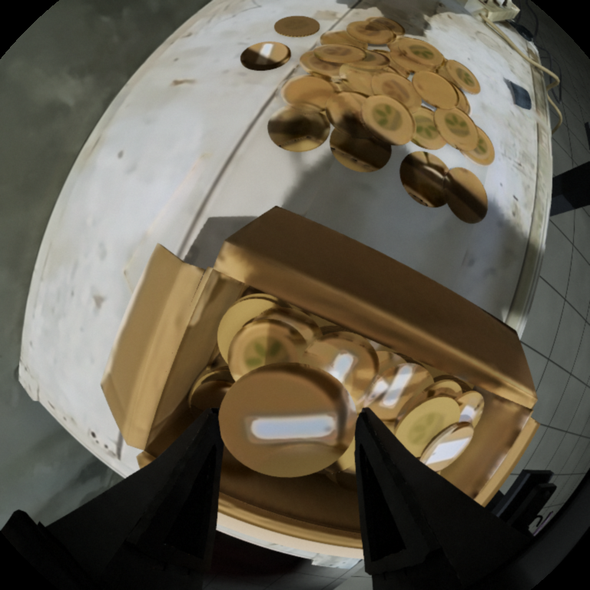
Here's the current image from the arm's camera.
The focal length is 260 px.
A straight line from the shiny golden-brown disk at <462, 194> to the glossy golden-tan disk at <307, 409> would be 221 millimeters long.
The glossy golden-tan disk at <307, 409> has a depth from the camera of 91 millimeters.
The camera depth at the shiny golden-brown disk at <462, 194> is 189 millimeters.
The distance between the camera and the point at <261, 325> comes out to 164 millimeters.
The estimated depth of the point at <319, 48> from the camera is 185 millimeters.
